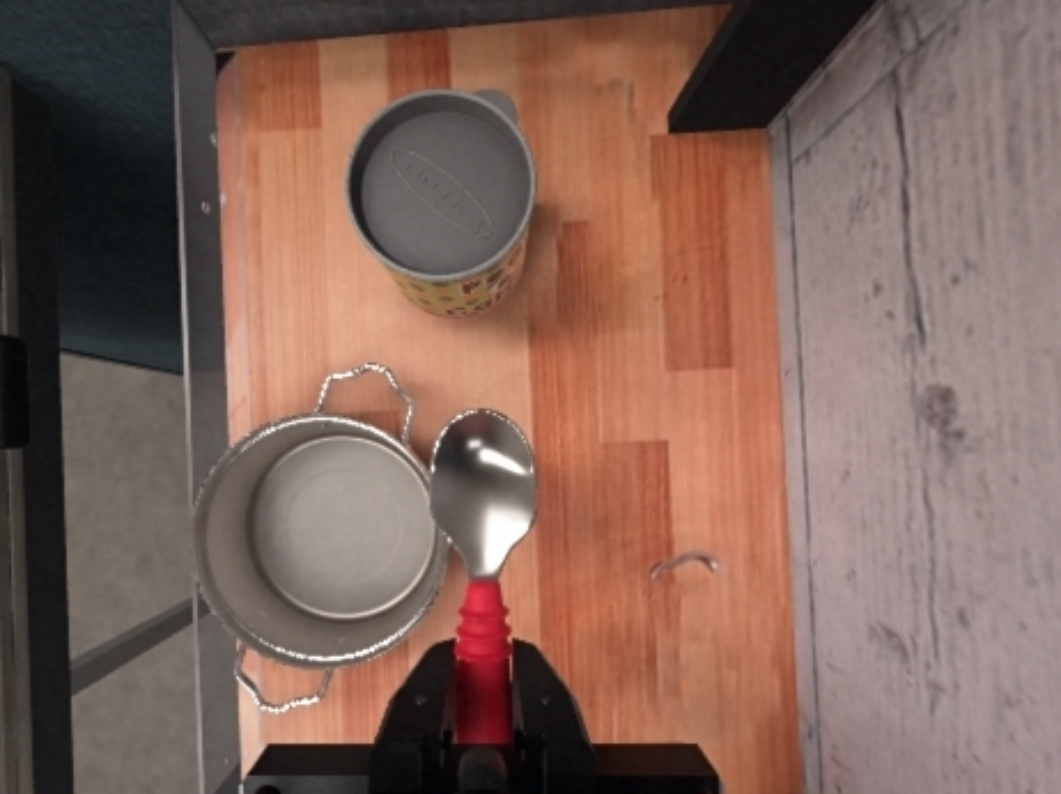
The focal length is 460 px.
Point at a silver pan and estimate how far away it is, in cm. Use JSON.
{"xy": [341, 567], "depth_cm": 22.2}
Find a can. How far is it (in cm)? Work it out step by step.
Location: (430, 207)
Endpoints: (347, 204), (535, 204)
Span in pixels = 535 - 347 = 188 px
Actual span: about 6.7 cm
Depth = focal length * actual span / span in pixels = 460 * 6.7 / 188 = 16.4 cm
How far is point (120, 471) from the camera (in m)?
1.13
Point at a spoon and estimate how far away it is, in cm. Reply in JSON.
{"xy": [481, 457], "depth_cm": 14.6}
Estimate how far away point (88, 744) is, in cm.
112.6
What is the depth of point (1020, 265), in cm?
11.7
